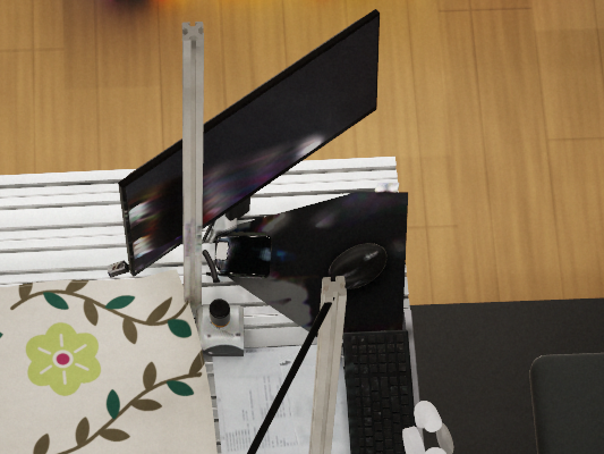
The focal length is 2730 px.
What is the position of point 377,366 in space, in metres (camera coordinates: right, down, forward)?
(0.123, 0.224, 4.415)

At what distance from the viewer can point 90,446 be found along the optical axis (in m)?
4.36

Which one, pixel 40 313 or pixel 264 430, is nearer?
pixel 264 430

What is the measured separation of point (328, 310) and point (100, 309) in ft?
3.36

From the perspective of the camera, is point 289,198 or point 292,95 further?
point 289,198

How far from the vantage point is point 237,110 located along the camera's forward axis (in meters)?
4.15

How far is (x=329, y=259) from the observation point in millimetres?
4515

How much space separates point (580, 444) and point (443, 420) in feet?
1.83

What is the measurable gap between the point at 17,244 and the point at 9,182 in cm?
11.8

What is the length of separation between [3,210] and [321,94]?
2.005 feet

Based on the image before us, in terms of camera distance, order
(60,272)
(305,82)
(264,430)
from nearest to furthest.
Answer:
1. (264,430)
2. (305,82)
3. (60,272)

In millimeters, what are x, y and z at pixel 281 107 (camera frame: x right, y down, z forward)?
(-32, -186, 4237)

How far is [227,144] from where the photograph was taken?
420.7cm

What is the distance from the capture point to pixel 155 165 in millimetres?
4100

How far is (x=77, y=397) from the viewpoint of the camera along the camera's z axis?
439.8 cm

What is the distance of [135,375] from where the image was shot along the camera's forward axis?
442.0 centimetres

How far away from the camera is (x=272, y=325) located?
4.48 metres
